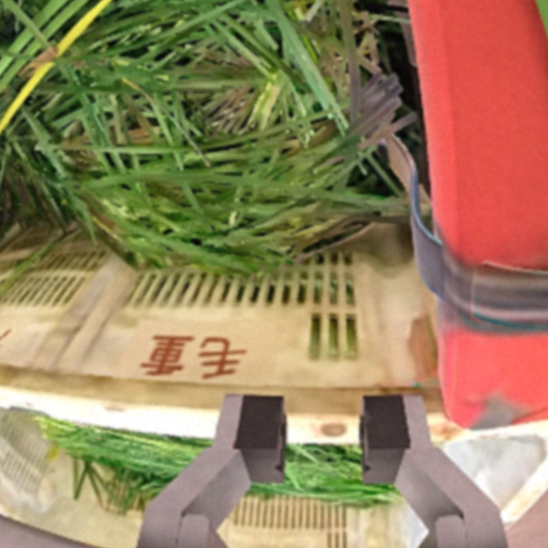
Question: Tell me how far into the scene the spot at pixel <290, 72> sits, measured from the camera.
Answer: 20.2 centimetres

Question: Tell me how far into the scene the spot at pixel <462, 263> sits, measured from the camera.
Answer: 9.3 centimetres

Question: Tell me how far into the scene the spot at pixel <257, 63> sits, measured from the camera.
Answer: 20.7 centimetres

Question: Tell me how far into the scene the spot at pixel <248, 536> sits, measured from the camera.
Answer: 49.3 centimetres

Question: Tell me how far into the scene the spot at pixel <142, 88> sits, measured from the camera.
Answer: 21.0 centimetres

